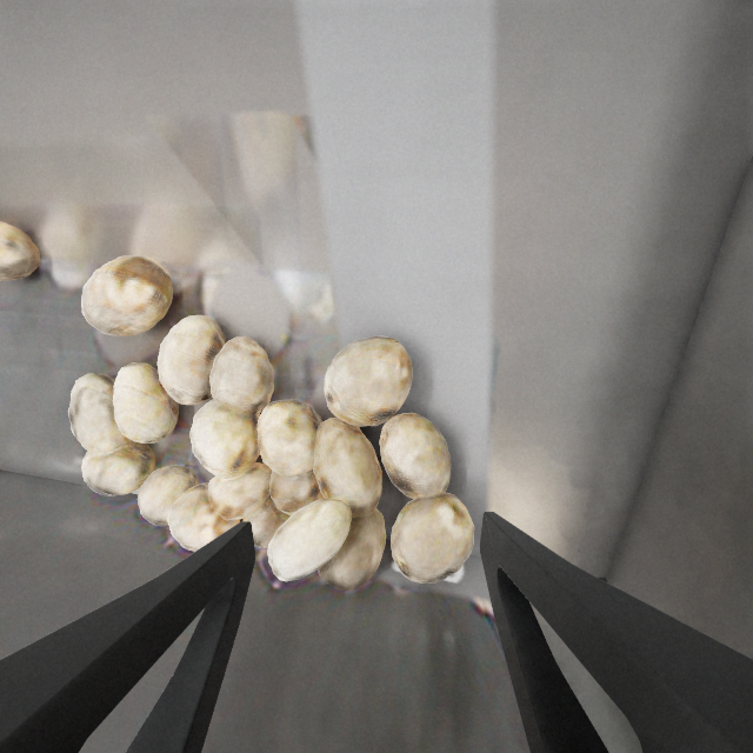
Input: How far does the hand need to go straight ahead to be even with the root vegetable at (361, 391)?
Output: 8.8 cm
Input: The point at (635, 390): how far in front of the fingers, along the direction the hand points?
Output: 9.7 cm
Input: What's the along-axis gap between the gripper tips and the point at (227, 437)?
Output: 10.0 cm
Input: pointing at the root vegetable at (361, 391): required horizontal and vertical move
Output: left by 0.5 cm, up by 1.2 cm
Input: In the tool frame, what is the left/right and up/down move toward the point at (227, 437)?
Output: left by 8.3 cm, down by 2.1 cm
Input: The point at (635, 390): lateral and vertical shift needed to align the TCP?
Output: right by 14.4 cm, up by 0.9 cm
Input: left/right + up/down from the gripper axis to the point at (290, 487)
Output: left by 5.1 cm, down by 5.9 cm
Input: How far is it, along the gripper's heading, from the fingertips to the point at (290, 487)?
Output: 10.5 cm
